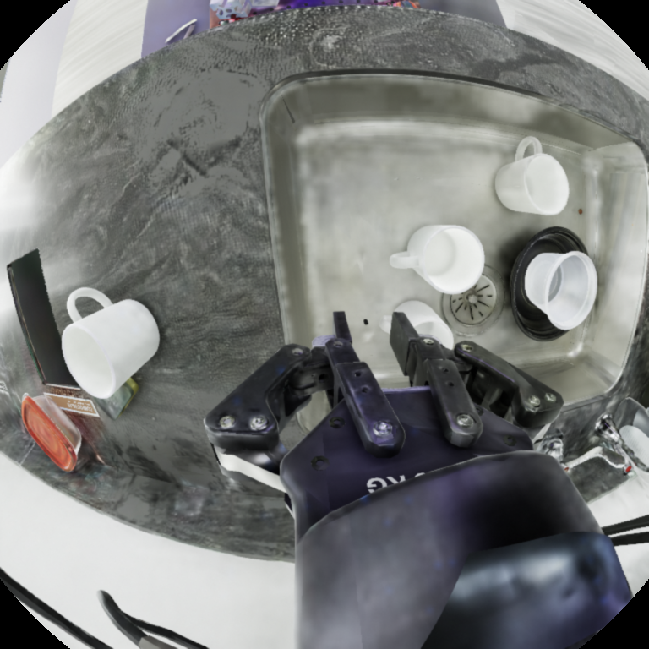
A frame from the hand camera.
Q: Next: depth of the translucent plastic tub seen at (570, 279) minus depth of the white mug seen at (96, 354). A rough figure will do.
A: Approx. 10 centimeters.
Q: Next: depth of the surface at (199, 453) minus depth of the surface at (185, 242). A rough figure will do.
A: Approx. 10 centimeters.
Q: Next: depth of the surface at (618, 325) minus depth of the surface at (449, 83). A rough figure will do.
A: Approx. 10 centimeters.
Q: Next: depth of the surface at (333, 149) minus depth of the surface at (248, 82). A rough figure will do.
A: Approx. 14 centimeters.
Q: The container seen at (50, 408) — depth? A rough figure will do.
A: Approx. 33 centimeters.
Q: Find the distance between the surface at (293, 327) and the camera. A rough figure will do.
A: Approx. 31 centimeters.
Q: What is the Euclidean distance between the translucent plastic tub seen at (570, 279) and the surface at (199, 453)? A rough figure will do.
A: Approx. 64 centimeters.
